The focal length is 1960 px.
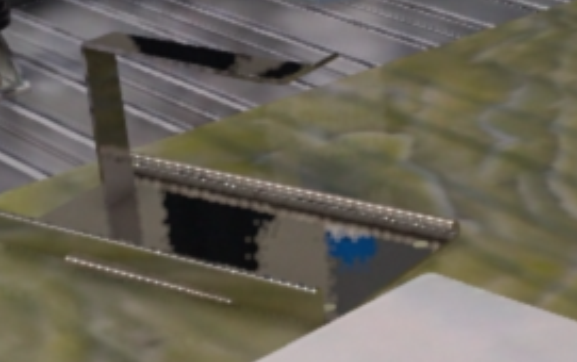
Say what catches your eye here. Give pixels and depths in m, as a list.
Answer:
- silver metal holder [179, 211]: 0.891 m

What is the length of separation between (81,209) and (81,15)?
0.313m

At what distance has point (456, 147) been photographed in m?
0.936

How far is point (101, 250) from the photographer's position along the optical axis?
32.96 inches

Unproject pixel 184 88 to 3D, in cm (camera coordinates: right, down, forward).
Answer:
(-5.6, -5.0, 105.6)

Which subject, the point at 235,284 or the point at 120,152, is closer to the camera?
the point at 235,284

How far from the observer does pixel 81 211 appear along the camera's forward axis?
2.962 ft

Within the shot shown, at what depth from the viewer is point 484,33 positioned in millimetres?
1087

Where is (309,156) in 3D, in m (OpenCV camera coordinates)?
(0.010, -0.012, 0.945)

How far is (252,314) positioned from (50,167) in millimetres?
212

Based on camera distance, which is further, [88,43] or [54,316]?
[88,43]

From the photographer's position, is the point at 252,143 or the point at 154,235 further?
the point at 252,143

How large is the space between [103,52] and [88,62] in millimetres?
10

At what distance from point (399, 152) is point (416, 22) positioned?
0.198 metres

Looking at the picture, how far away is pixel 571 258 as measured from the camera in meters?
0.811

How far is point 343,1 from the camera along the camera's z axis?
46.10 inches

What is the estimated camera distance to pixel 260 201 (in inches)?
35.13

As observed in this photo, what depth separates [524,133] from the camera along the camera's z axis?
0.944 meters
